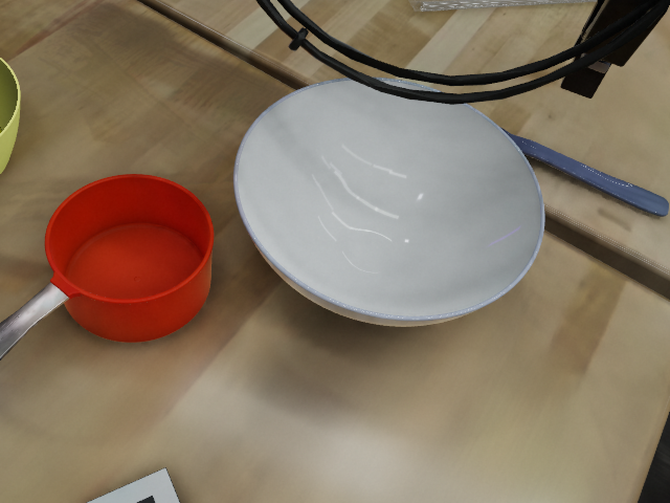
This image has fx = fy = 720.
Where along the depth axis is the white bowl at (387, 211), counting from the camera in m?
0.470 meters

For the log: distance between the white bowl at (387, 211) and the spot at pixel (69, 258) in m?
0.199 meters

From the spot at pixel (408, 301), how far is the red measuring cup at (132, 258) in m?
0.168 meters

distance the spot at pixel (283, 28) and the spot at pixel (473, 192)
Report lengths in m.
0.170 meters

Where along the depth axis is the spot at pixel (69, 258), counting from the camera in m?
0.423 meters

